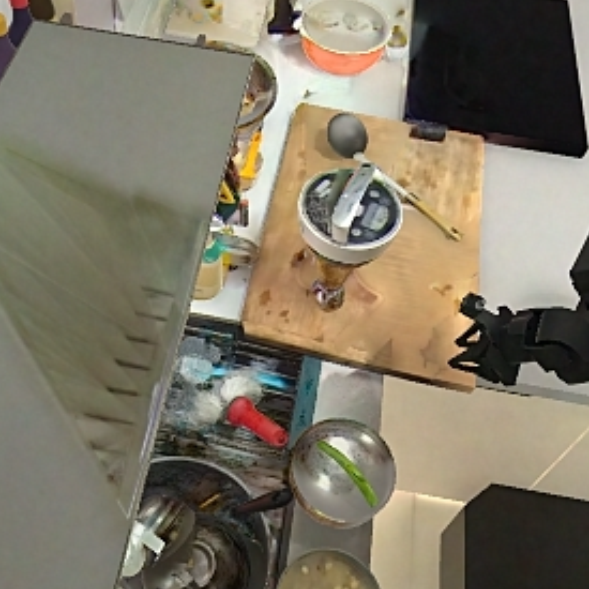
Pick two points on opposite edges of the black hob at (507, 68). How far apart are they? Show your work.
Real span ≈ 38.7 cm
Edges: (409, 57), (578, 76)
Span in the image = √((578 − 409)² + (76 − 57)²) = 170 px
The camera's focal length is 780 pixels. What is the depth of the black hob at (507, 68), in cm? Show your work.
Distance from the camera = focal length × real span ÷ span in the image = 780 × 38.7 ÷ 170 = 177.6 cm
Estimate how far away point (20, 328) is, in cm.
76.6
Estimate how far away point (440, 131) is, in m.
1.63
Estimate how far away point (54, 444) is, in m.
0.70
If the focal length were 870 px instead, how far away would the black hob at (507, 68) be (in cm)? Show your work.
Distance from the camera = focal length × real span ÷ span in the image = 870 × 38.7 ÷ 170 = 198.1 cm
